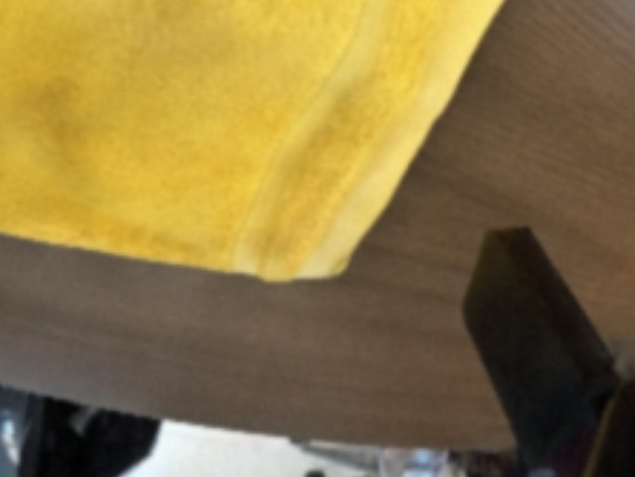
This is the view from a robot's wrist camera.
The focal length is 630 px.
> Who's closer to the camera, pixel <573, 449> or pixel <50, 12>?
Pixel <573, 449>
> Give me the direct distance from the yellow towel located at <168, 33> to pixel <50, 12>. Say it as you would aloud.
Three centimetres
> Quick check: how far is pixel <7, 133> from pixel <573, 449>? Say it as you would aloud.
Seventeen centimetres
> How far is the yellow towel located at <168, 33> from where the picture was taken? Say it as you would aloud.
Sixteen centimetres
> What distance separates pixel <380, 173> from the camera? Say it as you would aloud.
Twenty centimetres
